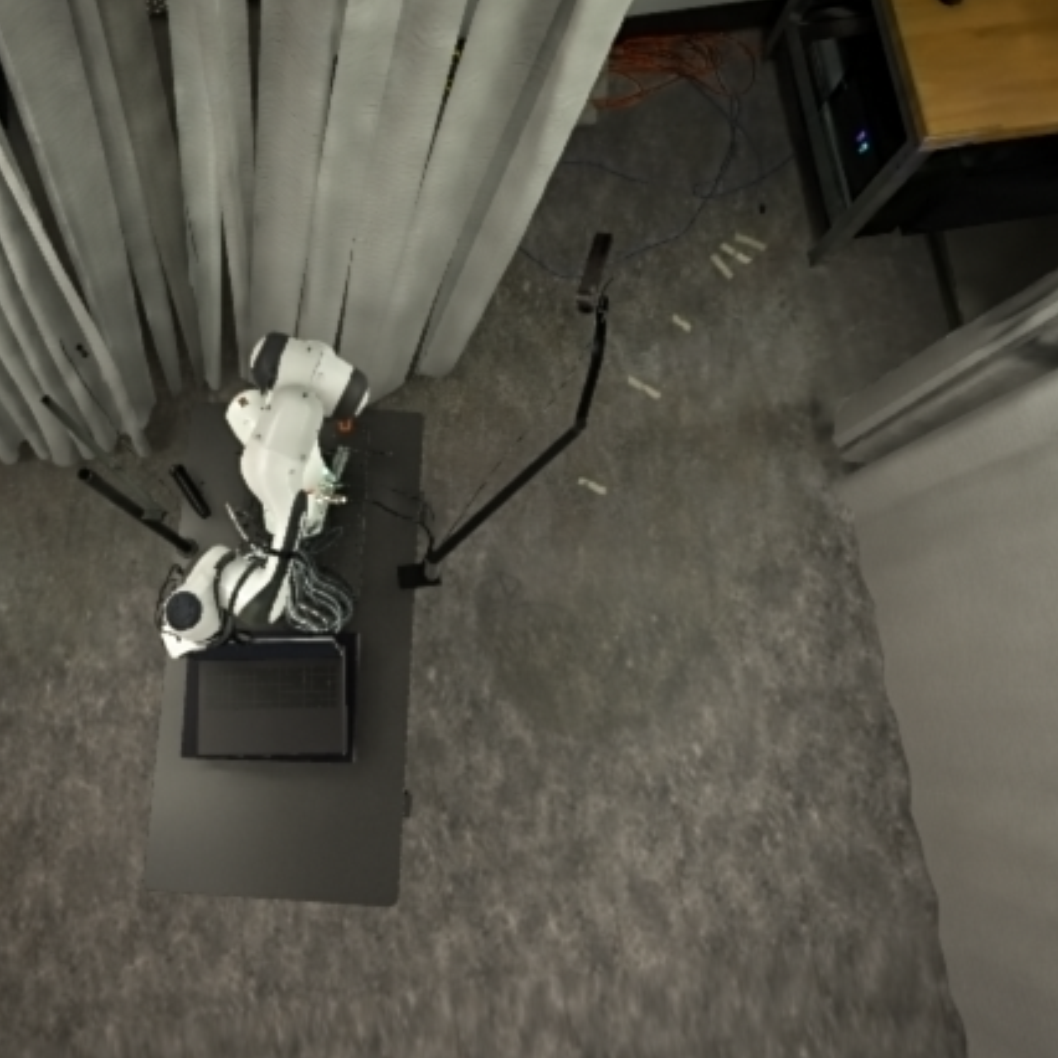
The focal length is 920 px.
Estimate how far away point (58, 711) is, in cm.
304.4
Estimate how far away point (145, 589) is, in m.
3.105
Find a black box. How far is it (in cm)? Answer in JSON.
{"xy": [353, 659], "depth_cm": 215.4}
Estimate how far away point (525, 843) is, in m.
2.935
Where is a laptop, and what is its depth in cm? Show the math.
Location: (281, 681)
Endpoints: (196, 698), (344, 695)
Apparent size = sqrt((344 - 196)^2 + (698 - 695)^2) = 148 px
True size: about 34.1 cm
Depth = focal length * true size / apparent size = 920 * 34.1 / 148 = 212.0 cm
